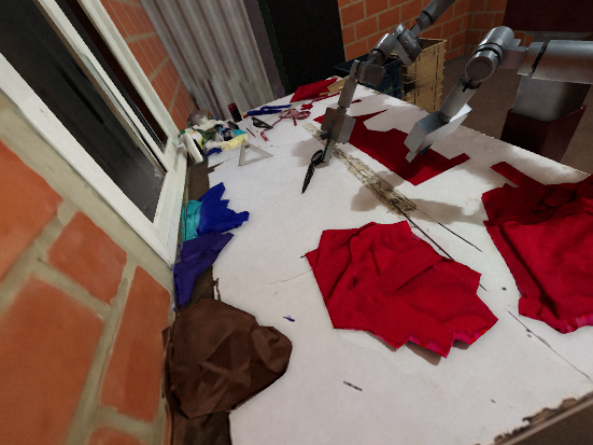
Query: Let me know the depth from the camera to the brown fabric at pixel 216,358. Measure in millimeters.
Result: 523 mm
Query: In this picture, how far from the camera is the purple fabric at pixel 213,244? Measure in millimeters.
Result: 812 mm
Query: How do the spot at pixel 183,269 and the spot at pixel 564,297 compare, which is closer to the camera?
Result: The spot at pixel 564,297
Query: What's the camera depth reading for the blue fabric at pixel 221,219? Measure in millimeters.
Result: 851 mm
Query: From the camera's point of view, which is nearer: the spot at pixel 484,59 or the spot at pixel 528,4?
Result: The spot at pixel 484,59
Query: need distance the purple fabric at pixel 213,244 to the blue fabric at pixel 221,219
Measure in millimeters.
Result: 89 mm
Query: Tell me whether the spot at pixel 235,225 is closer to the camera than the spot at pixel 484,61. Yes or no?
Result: No
